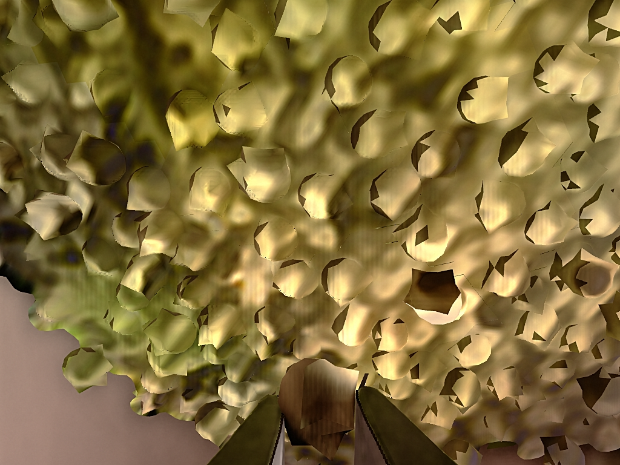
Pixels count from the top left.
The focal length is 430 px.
Input: How broad is the brown seed pod at (317, 423) (metres)?
Output: 0.014 m
Input: Estimate depth: the brown seed pod at (317, 423). Use metres.
Output: 0.070 m
